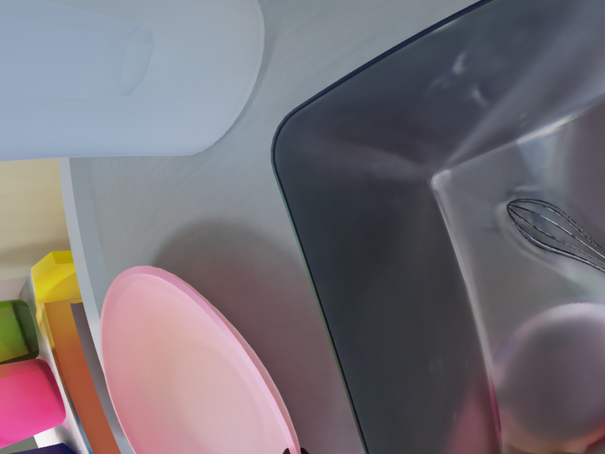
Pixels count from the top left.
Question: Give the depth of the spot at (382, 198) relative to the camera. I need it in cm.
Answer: 25.9 centimeters

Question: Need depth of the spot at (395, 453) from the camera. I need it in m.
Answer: 0.166 meters

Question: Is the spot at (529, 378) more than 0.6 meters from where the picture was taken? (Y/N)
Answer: N

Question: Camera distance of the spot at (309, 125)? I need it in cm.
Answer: 17.8 centimeters

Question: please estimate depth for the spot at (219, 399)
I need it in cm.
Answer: 19.6 centimeters

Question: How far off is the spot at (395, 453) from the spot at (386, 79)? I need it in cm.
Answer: 19.8 centimeters

